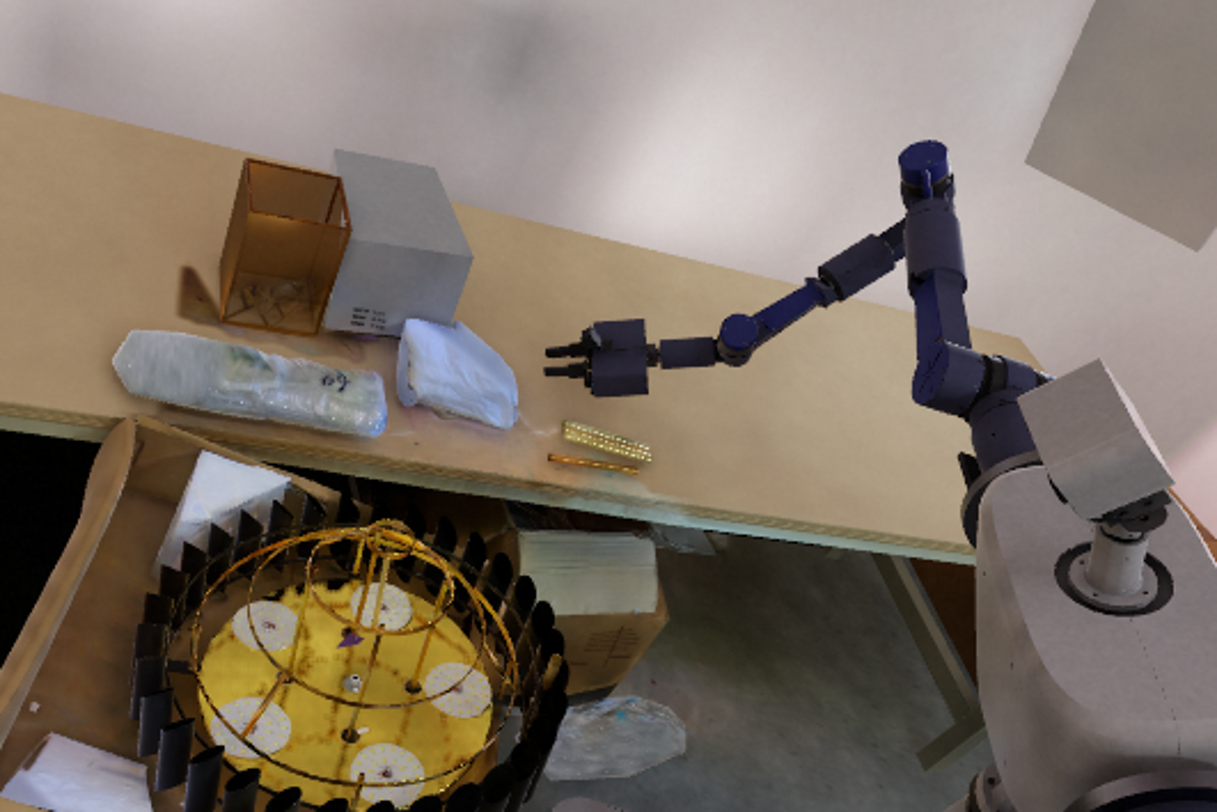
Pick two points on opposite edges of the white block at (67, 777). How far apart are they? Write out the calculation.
Real size: about 13.3 cm
Endpoints: (20, 763), (150, 802)
Size in the image = sqrt((150 - 20)^2 + (802 - 763)^2) = 136 px
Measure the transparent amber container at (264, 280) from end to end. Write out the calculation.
Real size: about 23.9 cm
Endpoints: (267, 327), (303, 170)
Size in the image = sqrt((303 - 267)^2 + (327 - 170)^2) = 161 px
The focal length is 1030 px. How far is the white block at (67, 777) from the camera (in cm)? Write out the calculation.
Depth = focal length * real size / size in the image = 1030 * 13.3 / 136 = 100.7 cm
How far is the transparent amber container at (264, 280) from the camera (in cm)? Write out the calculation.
Depth = focal length * real size / size in the image = 1030 * 23.9 / 161 = 152.9 cm
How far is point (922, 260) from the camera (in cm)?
137.8
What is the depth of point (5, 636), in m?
1.752
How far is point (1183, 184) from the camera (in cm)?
204.4
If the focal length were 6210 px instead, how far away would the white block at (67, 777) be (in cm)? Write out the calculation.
Depth = focal length * real size / size in the image = 6210 * 13.3 / 136 = 607.3 cm
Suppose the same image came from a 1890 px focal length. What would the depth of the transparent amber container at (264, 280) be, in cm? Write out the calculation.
Depth = focal length * real size / size in the image = 1890 * 23.9 / 161 = 280.6 cm
